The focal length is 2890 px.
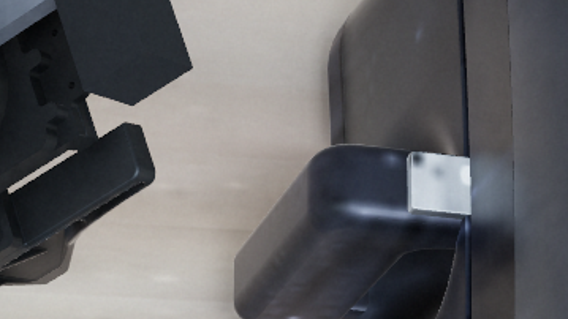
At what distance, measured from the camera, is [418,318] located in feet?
3.69

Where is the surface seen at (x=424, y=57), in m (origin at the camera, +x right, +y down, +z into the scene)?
(0.054, -0.039, 1.110)

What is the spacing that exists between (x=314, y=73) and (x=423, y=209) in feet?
0.67

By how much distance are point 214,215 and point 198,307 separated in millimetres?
42

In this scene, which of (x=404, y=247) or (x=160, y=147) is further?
(x=160, y=147)

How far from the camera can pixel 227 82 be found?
4.021ft

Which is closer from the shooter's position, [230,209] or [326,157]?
[326,157]

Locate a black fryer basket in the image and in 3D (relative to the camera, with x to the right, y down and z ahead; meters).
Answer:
(408, 296), at (0.049, 0.054, 1.136)

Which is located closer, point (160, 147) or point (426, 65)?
point (426, 65)

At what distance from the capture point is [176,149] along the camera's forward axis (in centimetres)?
120.7

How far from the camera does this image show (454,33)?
3.550 ft

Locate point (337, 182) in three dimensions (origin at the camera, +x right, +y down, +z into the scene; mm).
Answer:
(19, 8, 1047)

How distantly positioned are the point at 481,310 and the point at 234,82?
0.793ft

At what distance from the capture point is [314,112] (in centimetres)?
123.1

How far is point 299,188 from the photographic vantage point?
3.498 feet

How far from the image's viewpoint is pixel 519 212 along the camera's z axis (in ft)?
3.26

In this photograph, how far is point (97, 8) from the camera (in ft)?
2.92

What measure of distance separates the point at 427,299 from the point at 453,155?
8.4cm
